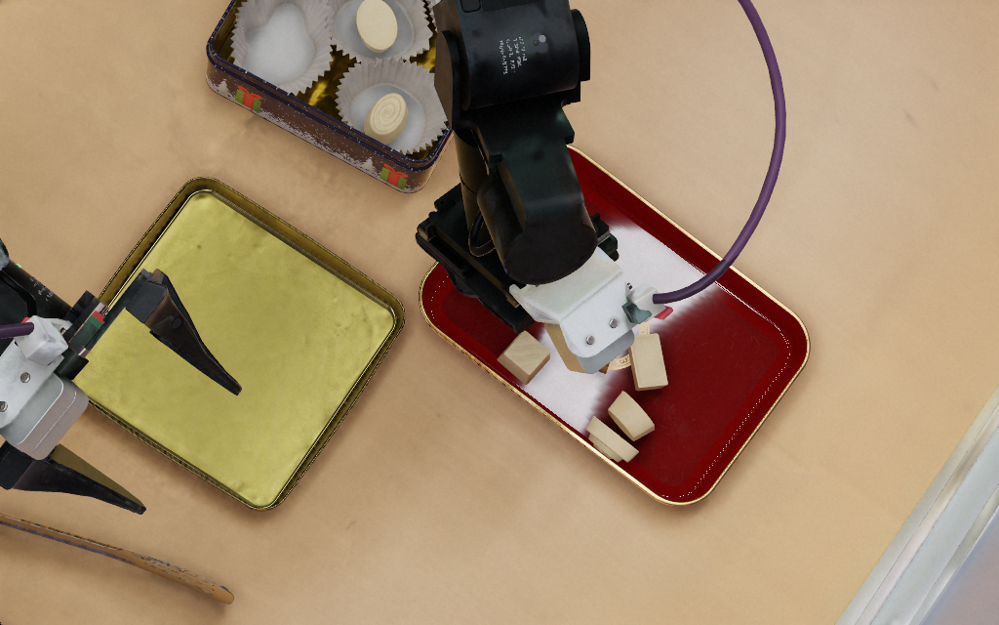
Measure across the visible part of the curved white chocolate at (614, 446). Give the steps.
True size ≈ 3.6 cm
Edge pixels: (587, 425), (630, 459)
Size in the image = √((630 - 587)² + (459 - 425)²) = 55 px
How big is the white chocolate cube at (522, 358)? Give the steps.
True size ≈ 2.8 cm
Edge pixels: (511, 372), (538, 341)
Size in the image = √((538 - 511)² + (372 - 341)²) = 41 px
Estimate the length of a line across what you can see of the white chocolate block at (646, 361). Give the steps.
True size ≈ 3.8 cm
Edge pixels: (642, 335), (652, 389)
Size in the image = √((652 - 642)² + (389 - 335)²) = 55 px
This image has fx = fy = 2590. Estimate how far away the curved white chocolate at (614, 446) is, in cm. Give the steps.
Depth = focal length · true size / size in the image = 2590 · 3.6 / 55 = 169.5 cm
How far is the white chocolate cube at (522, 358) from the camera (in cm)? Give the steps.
Depth = focal length · true size / size in the image = 2590 · 2.8 / 41 = 176.9 cm
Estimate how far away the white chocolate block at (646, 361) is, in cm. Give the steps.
Depth = focal length · true size / size in the image = 2590 · 3.8 / 55 = 178.9 cm
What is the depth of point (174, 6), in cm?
178.1
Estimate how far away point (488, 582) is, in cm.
169.1
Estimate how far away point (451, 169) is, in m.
1.776
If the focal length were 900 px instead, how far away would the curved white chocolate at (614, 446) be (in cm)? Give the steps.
Depth = focal length · true size / size in the image = 900 · 3.6 / 55 = 58.9 cm
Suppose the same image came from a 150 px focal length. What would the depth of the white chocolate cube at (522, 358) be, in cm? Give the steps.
Depth = focal length · true size / size in the image = 150 · 2.8 / 41 = 10.2 cm
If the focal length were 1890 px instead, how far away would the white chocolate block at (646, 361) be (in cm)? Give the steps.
Depth = focal length · true size / size in the image = 1890 · 3.8 / 55 = 130.6 cm
